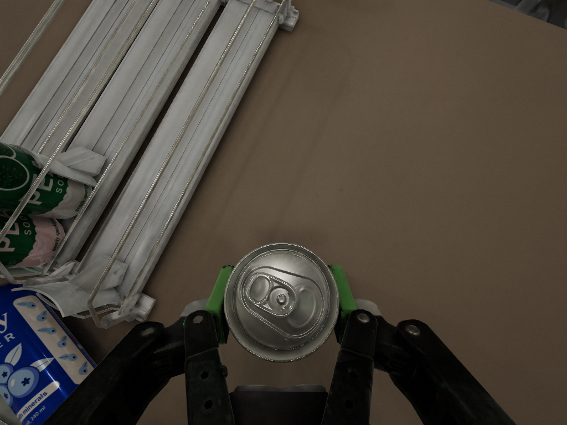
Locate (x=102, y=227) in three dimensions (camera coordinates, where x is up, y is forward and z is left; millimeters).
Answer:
(-15, 244, 185)

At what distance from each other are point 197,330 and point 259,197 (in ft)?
0.572

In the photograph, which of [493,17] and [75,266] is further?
[493,17]

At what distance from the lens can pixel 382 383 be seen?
0.229m

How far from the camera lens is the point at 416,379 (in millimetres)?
100

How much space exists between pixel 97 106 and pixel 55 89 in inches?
2.10

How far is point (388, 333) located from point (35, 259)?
0.969 ft

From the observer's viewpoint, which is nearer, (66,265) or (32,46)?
(66,265)

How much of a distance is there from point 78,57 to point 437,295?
47.3cm

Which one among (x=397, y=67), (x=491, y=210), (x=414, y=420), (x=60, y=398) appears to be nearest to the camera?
(x=60, y=398)

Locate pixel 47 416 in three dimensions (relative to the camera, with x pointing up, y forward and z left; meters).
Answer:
(-0.153, 0.179, 0.177)

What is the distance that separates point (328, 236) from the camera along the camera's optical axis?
0.251 m

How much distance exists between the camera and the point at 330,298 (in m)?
0.112

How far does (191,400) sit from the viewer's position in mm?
69

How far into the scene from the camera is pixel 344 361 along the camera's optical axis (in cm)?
8.0

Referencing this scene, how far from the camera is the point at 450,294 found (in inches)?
9.50

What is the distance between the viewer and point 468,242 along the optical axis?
25.0 cm

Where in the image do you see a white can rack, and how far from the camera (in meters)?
[107, 262], 0.227 meters
